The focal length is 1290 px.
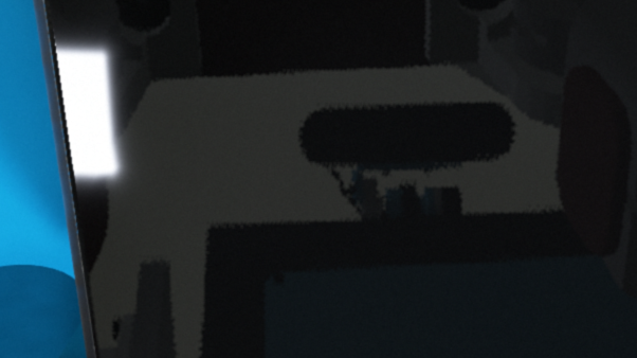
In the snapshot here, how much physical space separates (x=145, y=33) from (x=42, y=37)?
0.034ft

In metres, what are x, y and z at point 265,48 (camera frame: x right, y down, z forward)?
(-0.005, -0.013, 0.126)

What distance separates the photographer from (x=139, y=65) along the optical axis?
0.415 feet

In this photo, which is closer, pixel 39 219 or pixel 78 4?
pixel 78 4

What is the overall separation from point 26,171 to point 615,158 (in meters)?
0.097

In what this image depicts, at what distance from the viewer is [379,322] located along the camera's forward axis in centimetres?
14.4

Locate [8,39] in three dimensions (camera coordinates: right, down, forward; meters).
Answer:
(-0.044, -0.020, 0.184)

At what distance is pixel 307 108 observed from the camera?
130 millimetres

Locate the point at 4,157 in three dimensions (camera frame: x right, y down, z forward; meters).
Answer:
(-0.047, -0.003, 0.194)

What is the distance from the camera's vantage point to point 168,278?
5.52 inches

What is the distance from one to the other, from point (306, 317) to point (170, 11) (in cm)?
4.0

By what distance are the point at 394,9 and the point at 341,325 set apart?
0.039m

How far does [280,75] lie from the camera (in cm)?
12.8

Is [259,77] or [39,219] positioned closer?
[259,77]

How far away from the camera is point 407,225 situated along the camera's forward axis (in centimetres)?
13.8

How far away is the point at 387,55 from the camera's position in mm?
127

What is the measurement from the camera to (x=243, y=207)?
136mm

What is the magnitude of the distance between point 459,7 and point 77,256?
49 millimetres

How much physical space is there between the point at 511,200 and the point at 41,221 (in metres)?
0.090

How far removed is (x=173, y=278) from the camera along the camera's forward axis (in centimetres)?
14.0
